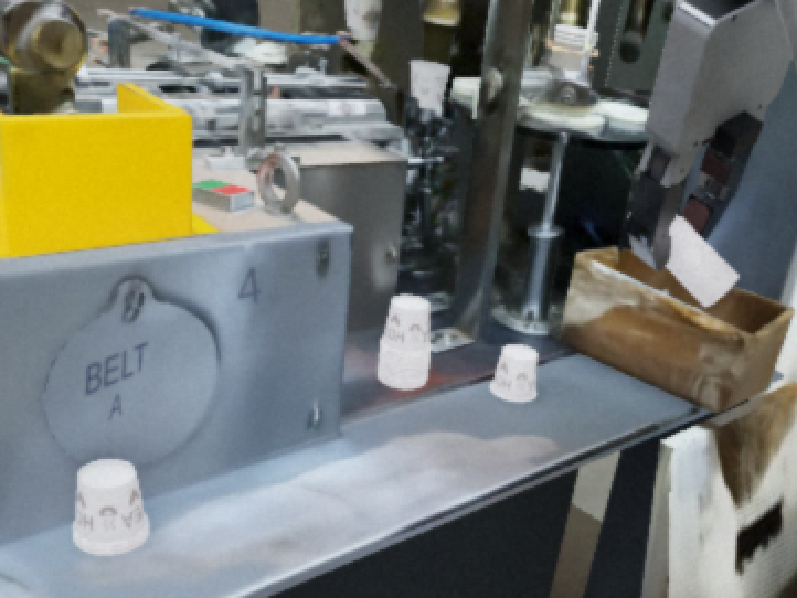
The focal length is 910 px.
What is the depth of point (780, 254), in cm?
97.5
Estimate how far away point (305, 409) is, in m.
0.745
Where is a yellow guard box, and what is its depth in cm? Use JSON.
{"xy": [129, 177], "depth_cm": 57.7}
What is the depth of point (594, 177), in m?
1.217
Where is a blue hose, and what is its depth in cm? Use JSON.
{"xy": [250, 29], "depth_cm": 94.5}
